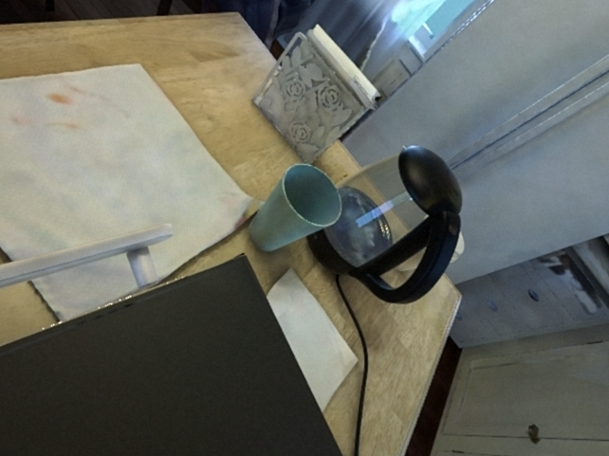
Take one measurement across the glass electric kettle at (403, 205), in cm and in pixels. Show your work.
Actual size: about 21.1 cm
Edge pixels: (356, 279), (437, 154)
Size in pixels = sqrt((437 - 356)^2 + (279 - 154)^2) = 149 px
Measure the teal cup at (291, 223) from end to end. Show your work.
Actual size: about 13.2 cm
Edge pixels: (273, 250), (326, 174)
Size in pixels = sqrt((326 - 273)^2 + (250 - 174)^2) = 93 px
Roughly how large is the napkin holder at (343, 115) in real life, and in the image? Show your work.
Actual size: about 16.0 cm
Edge pixels: (277, 62), (340, 136)
Size in pixels = sqrt((340 - 277)^2 + (136 - 62)^2) = 97 px
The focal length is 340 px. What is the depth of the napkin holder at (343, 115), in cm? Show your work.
Depth = focal length * actual size / size in pixels = 340 * 16.0 / 97 = 56.1 cm
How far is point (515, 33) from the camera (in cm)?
112.2
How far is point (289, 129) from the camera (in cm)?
60.8
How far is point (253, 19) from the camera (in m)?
1.051
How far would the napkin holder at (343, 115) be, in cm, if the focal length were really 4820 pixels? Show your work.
Depth = focal length * actual size / size in pixels = 4820 * 16.0 / 97 = 795.1 cm
